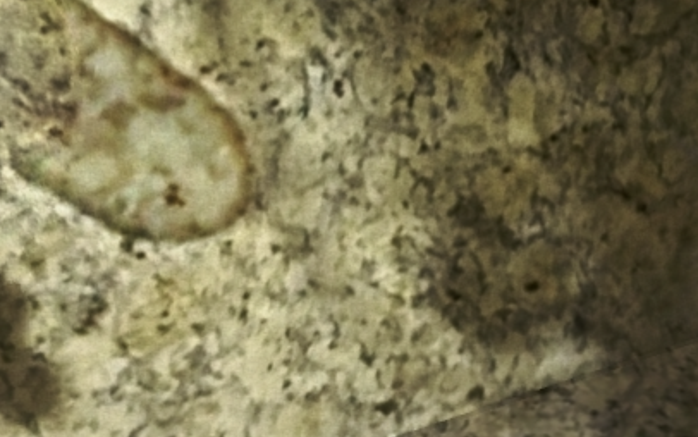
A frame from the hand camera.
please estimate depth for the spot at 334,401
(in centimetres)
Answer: 39.1
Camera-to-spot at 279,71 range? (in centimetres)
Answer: 31.9
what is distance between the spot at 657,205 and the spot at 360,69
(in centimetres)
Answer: 14.5
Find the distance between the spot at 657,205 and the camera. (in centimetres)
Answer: 36.8
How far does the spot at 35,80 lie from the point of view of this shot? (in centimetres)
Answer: 30.9
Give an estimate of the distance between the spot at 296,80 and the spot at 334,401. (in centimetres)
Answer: 15.0
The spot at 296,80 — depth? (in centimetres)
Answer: 32.2
